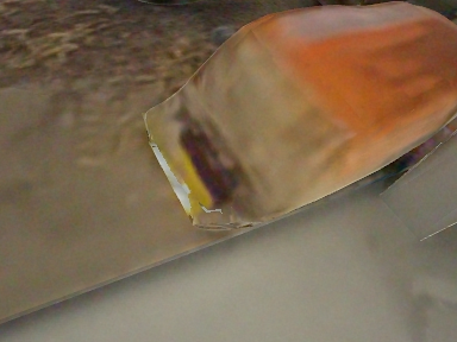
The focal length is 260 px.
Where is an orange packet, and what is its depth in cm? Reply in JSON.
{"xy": [260, 149], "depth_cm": 6.6}
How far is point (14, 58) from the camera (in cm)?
11.6
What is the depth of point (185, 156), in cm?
8.6
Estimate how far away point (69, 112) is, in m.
0.100
